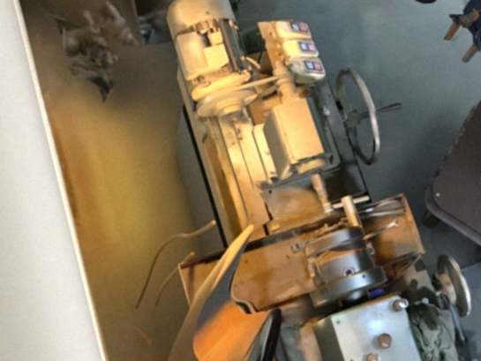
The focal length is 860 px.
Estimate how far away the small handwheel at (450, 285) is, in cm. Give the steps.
True size ≈ 18.5 cm
Edge pixels: (437, 259), (465, 316)
Apparent size = √((465 - 437)² + (316 - 259)²) = 64 px
Distance = focal length × true size / apparent size = 860 × 18.5 / 64 = 248.6 cm
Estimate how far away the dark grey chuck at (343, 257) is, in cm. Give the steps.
True size ≈ 17.1 cm
Edge pixels: (308, 270), (373, 247)
Apparent size = √((373 - 308)² + (270 - 247)²) = 69 px
Distance = focal length × true size / apparent size = 860 × 17.1 / 69 = 213.1 cm
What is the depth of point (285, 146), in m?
2.24
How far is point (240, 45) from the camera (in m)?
2.37
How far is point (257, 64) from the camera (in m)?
2.33
